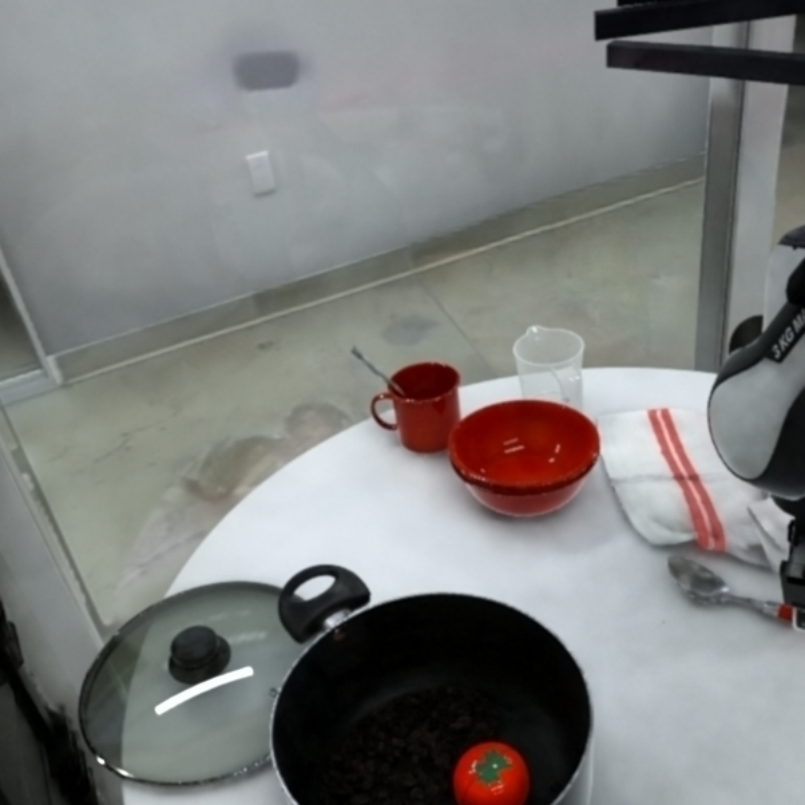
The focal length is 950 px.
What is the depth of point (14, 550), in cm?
119.4
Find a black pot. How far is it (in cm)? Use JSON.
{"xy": [554, 701], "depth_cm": 80.3}
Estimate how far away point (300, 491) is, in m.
1.127
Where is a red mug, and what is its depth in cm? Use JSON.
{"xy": [441, 400], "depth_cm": 109.9}
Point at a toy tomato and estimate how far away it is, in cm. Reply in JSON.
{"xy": [506, 785], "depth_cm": 72.7}
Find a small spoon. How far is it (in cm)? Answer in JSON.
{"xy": [706, 591], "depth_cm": 90.4}
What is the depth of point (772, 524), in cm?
91.5
